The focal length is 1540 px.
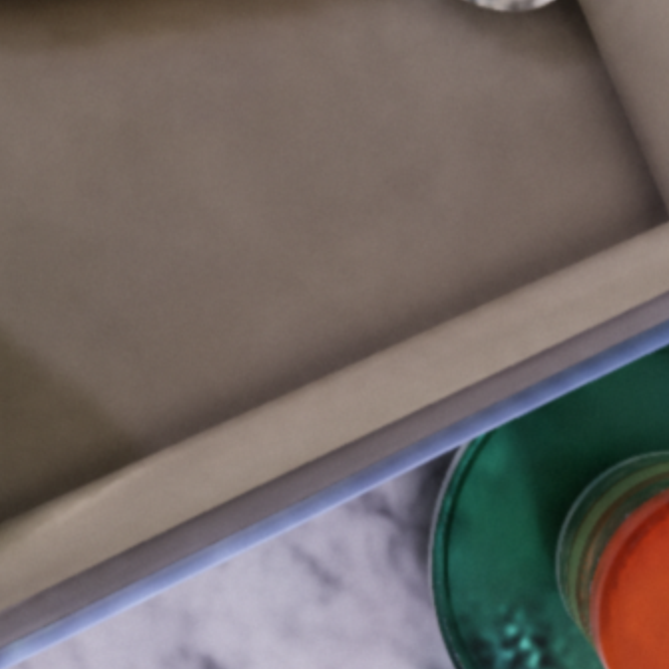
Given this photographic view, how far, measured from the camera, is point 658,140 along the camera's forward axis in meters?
0.285

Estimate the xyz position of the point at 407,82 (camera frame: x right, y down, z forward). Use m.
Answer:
(0.014, -0.048, 0.295)

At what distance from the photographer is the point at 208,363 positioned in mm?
297

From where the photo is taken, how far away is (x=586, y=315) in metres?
0.223

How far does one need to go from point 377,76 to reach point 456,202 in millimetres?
28

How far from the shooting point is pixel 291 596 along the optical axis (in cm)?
30.3

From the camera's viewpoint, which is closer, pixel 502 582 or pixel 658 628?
pixel 658 628

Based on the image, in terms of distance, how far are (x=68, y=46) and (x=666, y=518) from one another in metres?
0.141

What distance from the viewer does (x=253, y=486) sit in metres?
0.211

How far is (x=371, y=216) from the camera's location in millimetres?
297

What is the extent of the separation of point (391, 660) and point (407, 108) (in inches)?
4.27

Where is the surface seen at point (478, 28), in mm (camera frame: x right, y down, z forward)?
(27, -58, 296)

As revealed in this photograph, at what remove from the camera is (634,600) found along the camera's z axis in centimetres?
25.0

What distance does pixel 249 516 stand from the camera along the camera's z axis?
19.0 centimetres

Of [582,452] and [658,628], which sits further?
[582,452]

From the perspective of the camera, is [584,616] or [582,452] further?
[582,452]

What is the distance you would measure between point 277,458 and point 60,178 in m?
0.095

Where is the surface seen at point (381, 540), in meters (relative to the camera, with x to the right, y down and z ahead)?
(0.009, 0.041, 0.304)

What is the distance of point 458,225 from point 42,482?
9.5cm

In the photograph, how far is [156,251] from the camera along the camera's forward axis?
0.295m
